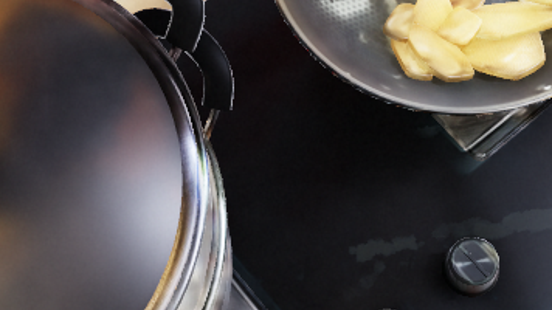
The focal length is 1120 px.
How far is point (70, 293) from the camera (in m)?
0.640
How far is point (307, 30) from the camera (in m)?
0.913
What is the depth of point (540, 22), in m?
0.924
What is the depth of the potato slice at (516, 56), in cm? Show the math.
Actual size ≈ 6.0 cm
Edges: (468, 61), (544, 54)
Size in pixels = sqrt((544 - 468)^2 + (61 - 54)^2) = 76 px
Depth = focal length * actual size / size in pixels = 1120 * 6.0 / 76 = 88.4 cm
